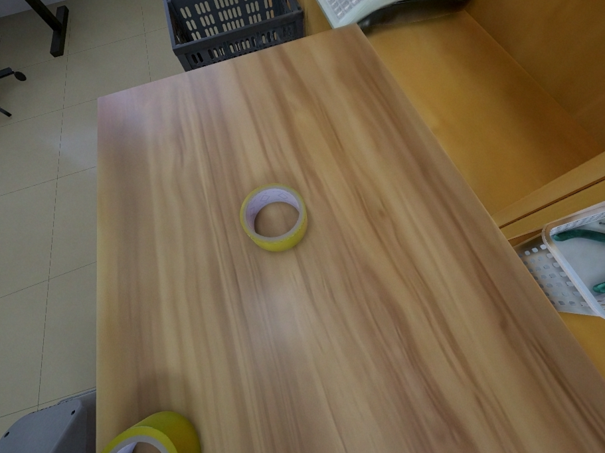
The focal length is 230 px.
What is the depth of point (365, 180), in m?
0.384
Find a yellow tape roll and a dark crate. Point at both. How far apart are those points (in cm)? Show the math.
Yellow tape roll: pixel (275, 193), depth ≈ 35.6 cm
Dark crate: pixel (194, 50), depth ≈ 84.3 cm
Difference across the image ≈ 68.8 cm
Depth difference = 84.3 − 35.6 = 48.7 cm
Total distance = √(difference across the image² + depth difference²) = √(68.8² + 48.7²) = 84.3 cm
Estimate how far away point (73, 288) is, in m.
1.141
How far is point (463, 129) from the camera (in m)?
0.459
